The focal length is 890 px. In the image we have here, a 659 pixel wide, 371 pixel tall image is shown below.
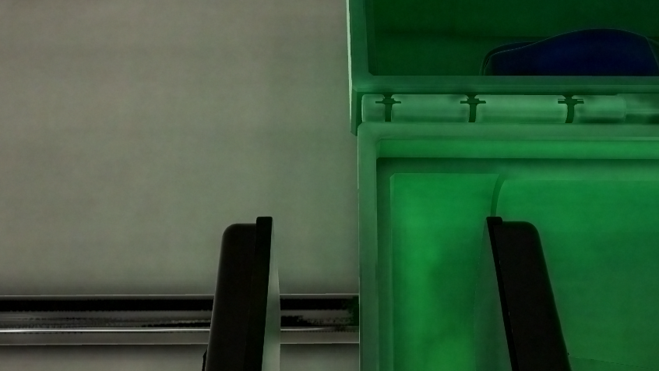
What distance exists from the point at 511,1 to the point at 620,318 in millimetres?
90

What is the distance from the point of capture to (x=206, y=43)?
23.0 cm

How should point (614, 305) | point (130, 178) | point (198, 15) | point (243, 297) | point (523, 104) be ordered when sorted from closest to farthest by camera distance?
point (243, 297)
point (523, 104)
point (614, 305)
point (130, 178)
point (198, 15)

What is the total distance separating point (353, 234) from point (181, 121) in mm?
52

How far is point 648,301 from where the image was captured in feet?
0.528

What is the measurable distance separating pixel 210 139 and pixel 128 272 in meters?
0.039

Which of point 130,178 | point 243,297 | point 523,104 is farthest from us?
point 130,178

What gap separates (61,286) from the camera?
0.609 ft

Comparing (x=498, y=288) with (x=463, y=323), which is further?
(x=463, y=323)

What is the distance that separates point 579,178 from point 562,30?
0.295ft

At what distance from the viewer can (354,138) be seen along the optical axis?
0.689ft

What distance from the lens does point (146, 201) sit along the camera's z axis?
19.9cm

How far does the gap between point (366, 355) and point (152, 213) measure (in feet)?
0.280

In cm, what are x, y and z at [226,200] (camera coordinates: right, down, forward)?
(-2.3, 0.3, 19.9)

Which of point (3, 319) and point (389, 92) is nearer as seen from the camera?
point (389, 92)

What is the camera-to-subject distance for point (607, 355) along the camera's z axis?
0.159 meters

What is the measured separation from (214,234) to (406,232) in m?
0.051

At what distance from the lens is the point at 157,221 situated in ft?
0.642

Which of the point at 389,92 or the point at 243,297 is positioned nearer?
the point at 243,297

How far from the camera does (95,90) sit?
0.220 meters

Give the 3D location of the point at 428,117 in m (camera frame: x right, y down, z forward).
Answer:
(0.015, -0.011, 0.137)

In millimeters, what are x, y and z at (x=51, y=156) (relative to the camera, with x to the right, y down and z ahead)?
(-65, -7, 207)

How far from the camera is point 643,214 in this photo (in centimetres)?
15.7
